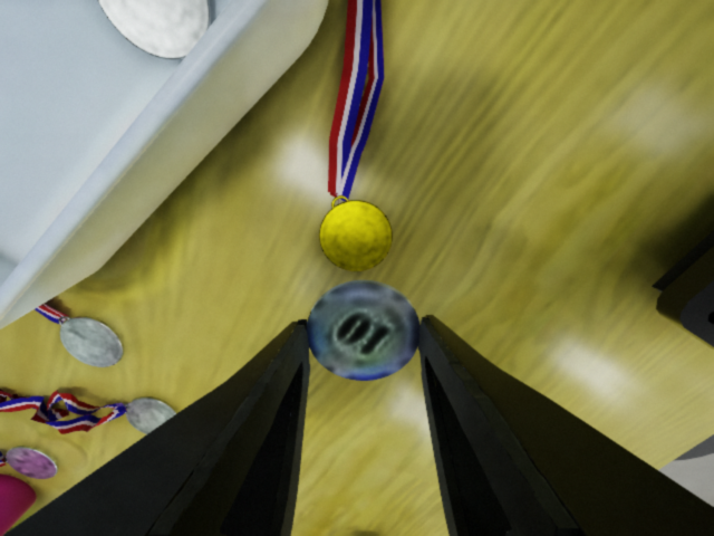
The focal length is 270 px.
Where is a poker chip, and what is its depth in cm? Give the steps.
Pixel: (363, 340)
Edges: (307, 330), (419, 330)
Size in the image = 419 - 307 = 112 px
Actual size ≈ 3.9 cm
Depth = focal length * actual size / size in the image = 270 * 3.9 / 112 = 9.4 cm
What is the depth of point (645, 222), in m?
0.132
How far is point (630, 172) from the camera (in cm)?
12.4
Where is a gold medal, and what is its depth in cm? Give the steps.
Pixel: (355, 233)
Edges: (323, 219), (389, 252)
Size in the image = sqrt((389 - 323)^2 + (252 - 219)^2) = 74 px
Actual size ≈ 3.7 cm
Depth = focal length * actual size / size in the image = 270 * 3.7 / 74 = 13.5 cm
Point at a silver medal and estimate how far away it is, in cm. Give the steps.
Pixel: (96, 336)
Edges: (61, 341), (122, 341)
Size in the image = 122 - 61 = 61 px
Actual size ≈ 3.8 cm
Depth = focal length * actual size / size in the image = 270 * 3.8 / 61 = 16.8 cm
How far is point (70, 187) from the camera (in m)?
0.132
